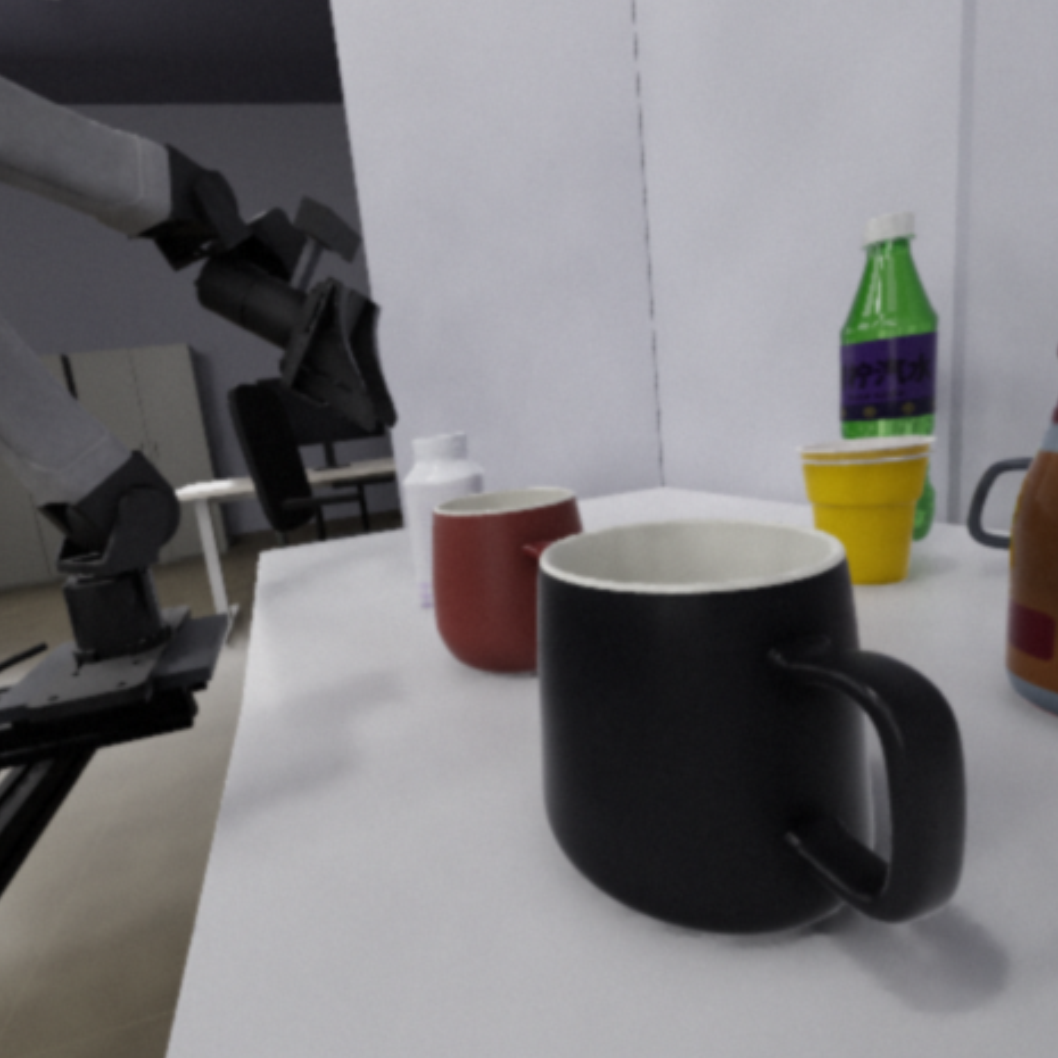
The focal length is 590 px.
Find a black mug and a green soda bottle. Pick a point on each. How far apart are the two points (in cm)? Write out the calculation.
Black mug: at (736, 722), depth: about 13.6 cm
Green soda bottle: at (886, 374), depth: about 43.2 cm
Gap across the image: about 30.0 cm
Depth gap = 43.2 - 13.6 = 29.6 cm
Straight-line distance = sqrt(gap across the image^2 + depth gap^2) = sqrt(30.0^2 + 29.6^2) = 42.1 cm
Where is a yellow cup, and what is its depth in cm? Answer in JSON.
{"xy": [897, 449], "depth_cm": 35.0}
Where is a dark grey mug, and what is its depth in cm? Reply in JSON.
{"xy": [990, 478], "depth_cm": 35.5}
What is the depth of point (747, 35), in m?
0.617
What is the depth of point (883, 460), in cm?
35.0
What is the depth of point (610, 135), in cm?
81.5
